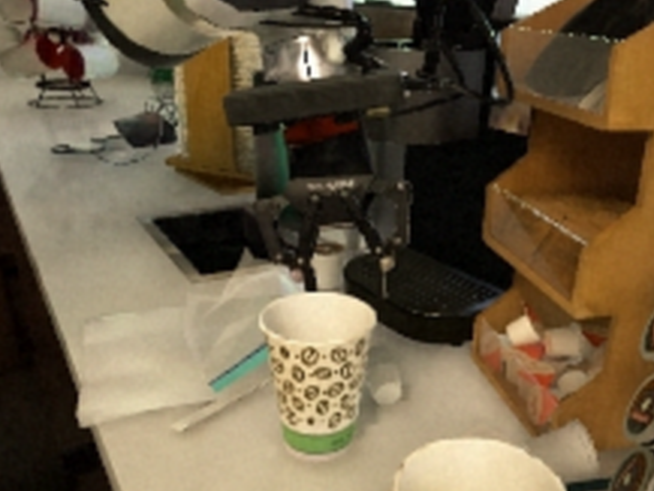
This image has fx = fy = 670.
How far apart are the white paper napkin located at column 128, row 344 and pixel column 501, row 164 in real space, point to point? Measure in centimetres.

43 cm

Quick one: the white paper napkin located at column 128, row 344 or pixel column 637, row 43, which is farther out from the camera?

the white paper napkin located at column 128, row 344

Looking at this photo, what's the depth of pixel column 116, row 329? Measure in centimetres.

73 cm

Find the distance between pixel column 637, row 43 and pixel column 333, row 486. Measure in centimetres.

38 cm

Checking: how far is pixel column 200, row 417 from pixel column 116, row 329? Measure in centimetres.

20 cm

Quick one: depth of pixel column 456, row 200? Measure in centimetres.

77 cm

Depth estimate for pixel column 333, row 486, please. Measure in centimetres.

50 cm

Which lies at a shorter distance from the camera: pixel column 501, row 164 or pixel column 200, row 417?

pixel column 200, row 417

